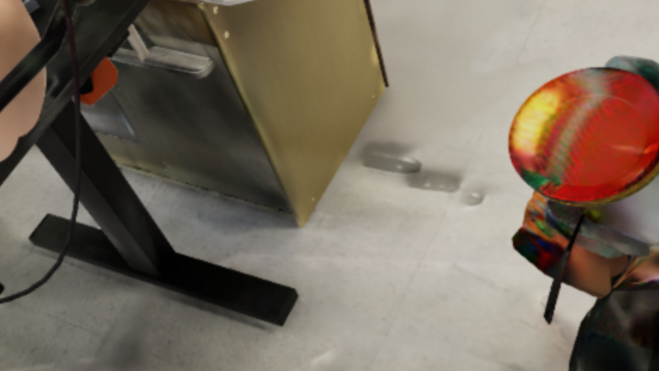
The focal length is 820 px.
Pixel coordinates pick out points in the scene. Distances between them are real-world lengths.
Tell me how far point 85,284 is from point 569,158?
46.25 inches

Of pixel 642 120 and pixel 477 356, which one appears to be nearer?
pixel 642 120

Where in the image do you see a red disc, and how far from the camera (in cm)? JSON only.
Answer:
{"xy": [561, 132], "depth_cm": 74.7}

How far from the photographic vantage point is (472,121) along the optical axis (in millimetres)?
1678

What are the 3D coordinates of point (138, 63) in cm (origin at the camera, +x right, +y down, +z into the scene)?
(-30.8, -19.6, 134.3)

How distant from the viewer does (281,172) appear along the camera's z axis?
148.4 cm

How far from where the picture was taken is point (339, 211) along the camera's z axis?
1.612 m

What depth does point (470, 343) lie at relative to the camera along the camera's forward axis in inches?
53.99

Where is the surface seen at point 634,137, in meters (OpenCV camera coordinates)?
(0.269, -0.043, 0.712)

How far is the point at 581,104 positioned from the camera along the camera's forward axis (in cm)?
75.3

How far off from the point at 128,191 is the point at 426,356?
0.581 metres

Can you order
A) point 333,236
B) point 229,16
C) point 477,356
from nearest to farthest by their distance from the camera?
point 229,16 < point 477,356 < point 333,236

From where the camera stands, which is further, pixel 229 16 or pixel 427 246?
pixel 427 246

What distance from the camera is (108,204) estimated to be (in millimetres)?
1385

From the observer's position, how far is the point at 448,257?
1.487 meters

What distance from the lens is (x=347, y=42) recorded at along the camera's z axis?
5.217 feet

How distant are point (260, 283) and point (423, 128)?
47.9cm

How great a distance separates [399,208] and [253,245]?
0.295 m
